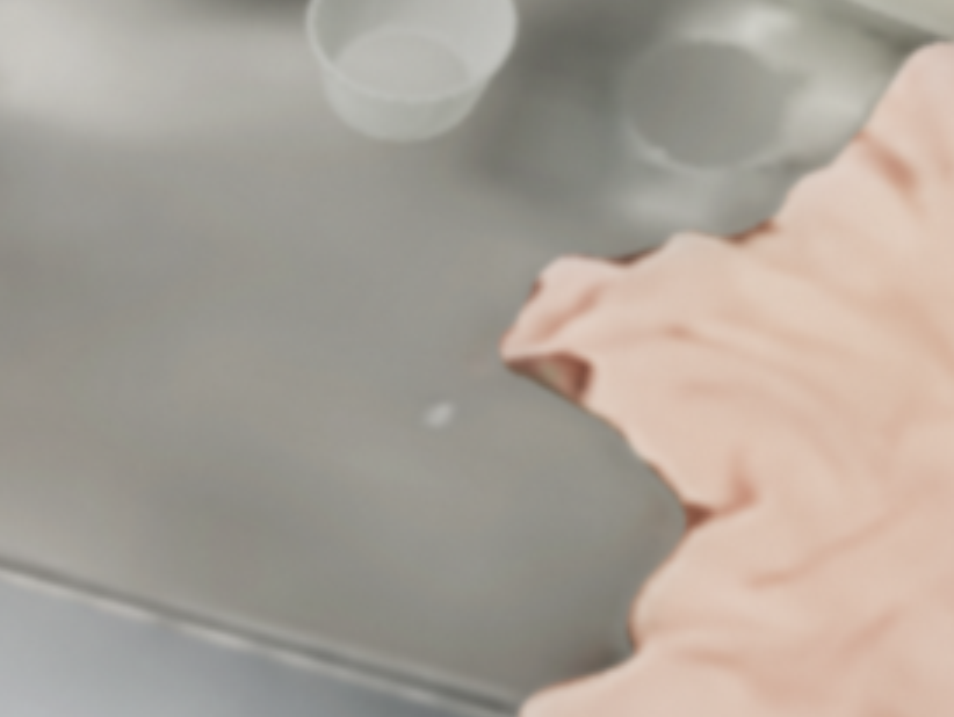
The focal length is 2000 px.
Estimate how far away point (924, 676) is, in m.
0.428
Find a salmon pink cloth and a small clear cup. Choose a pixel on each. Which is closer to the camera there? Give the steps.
Salmon pink cloth: at (893, 457), depth: about 45.7 cm
Small clear cup: at (391, 46), depth: about 52.0 cm
Compare the depths: 45.7 < 52.0
Answer: salmon pink cloth
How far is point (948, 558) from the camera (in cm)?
44.4
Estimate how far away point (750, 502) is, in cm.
45.0
